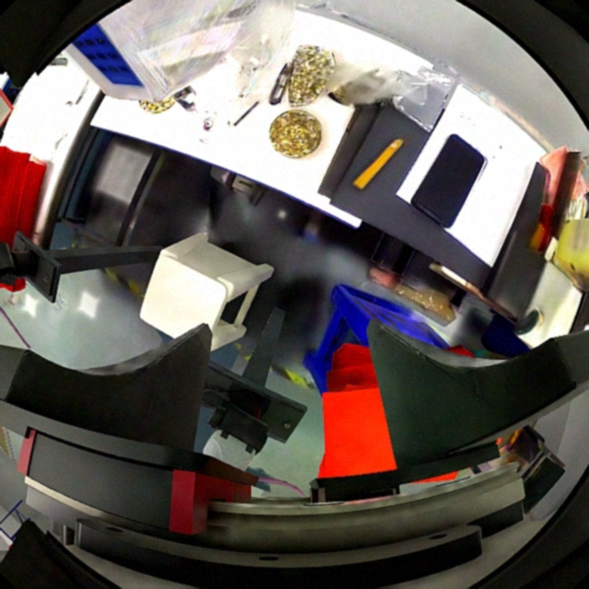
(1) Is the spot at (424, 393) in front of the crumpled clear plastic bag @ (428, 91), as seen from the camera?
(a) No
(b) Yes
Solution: b
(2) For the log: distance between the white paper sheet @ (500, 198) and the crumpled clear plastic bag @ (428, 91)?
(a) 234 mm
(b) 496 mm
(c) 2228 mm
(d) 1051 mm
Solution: a
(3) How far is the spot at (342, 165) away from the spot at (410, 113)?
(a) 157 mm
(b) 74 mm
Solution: a
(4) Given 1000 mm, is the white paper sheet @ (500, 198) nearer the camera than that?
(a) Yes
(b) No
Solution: a
